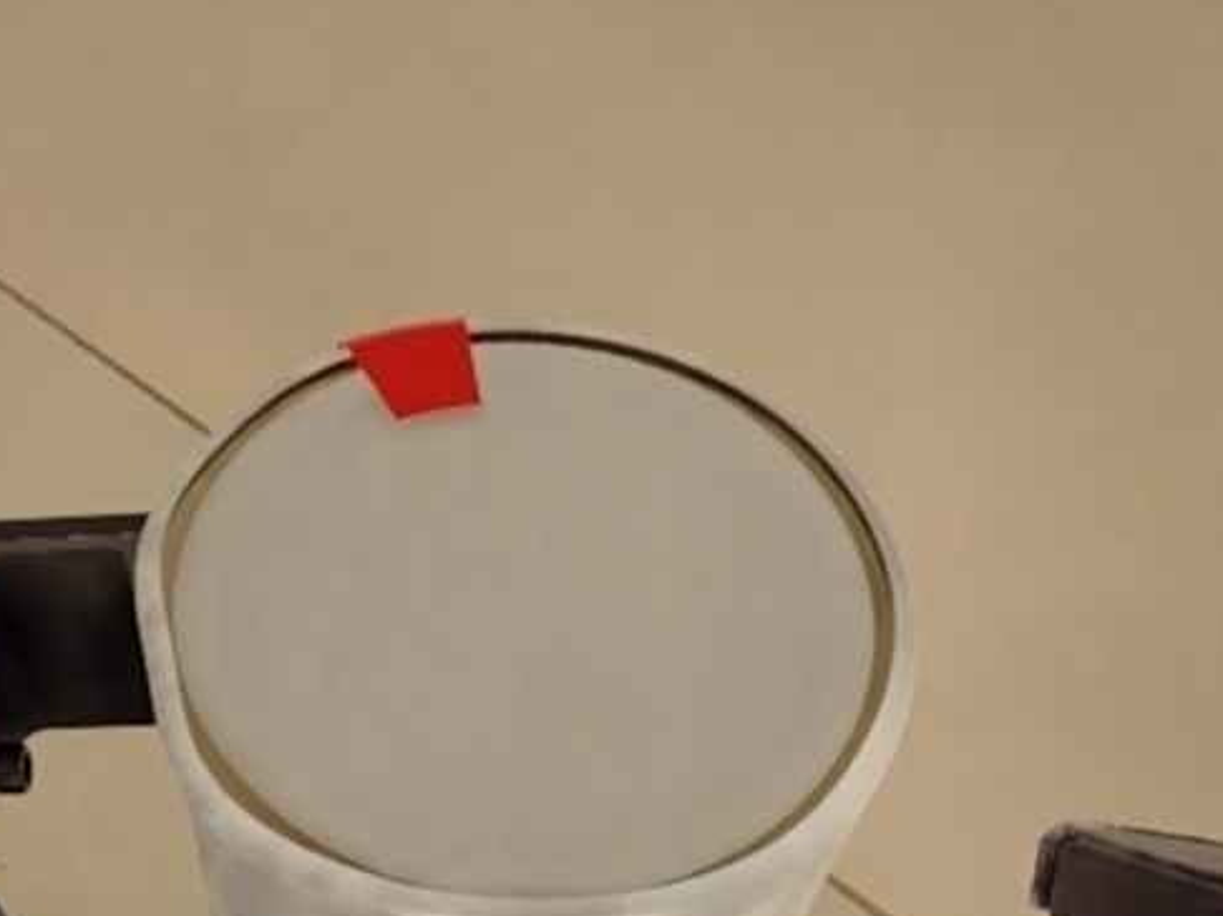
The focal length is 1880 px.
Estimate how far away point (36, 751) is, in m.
0.349
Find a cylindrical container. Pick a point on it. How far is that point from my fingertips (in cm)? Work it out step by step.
Where the fingertips would meet: at (446, 875), depth ≈ 11.3 cm
Cylindrical container: at (434, 607), depth ≈ 12.5 cm
Ahead = object depth − fingertip depth = 12.5 − 11.3 = 1.2 cm
Right of the fingertips ≈ 0.0 cm
Down from the fingertips ≈ -1.7 cm
Straight-line distance = √(ahead² + right² + down²) = √(1.2² + 0.0² + (-1.7)²) = 2.1 cm
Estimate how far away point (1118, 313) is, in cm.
40.2
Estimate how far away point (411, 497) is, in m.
0.131
